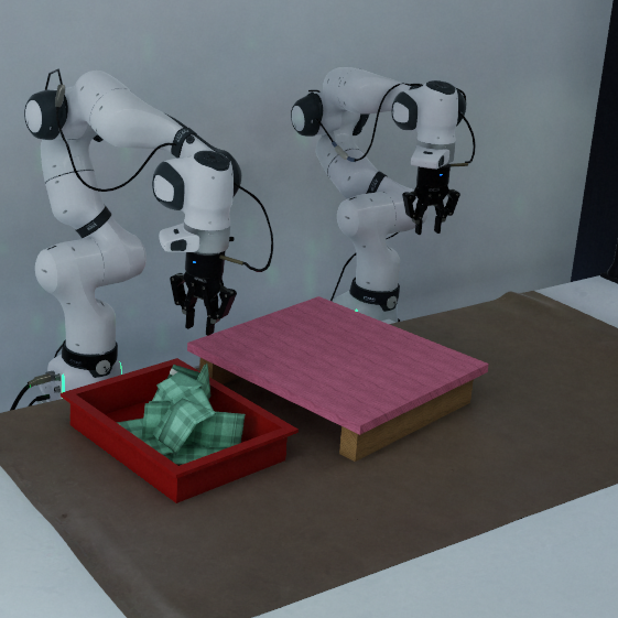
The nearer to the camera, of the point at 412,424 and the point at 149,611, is the point at 149,611.
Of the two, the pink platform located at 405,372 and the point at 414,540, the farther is the pink platform located at 405,372.
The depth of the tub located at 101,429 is two hundred twenty-six centimetres.
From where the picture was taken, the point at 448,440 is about two hundred forty-two centimetres away.
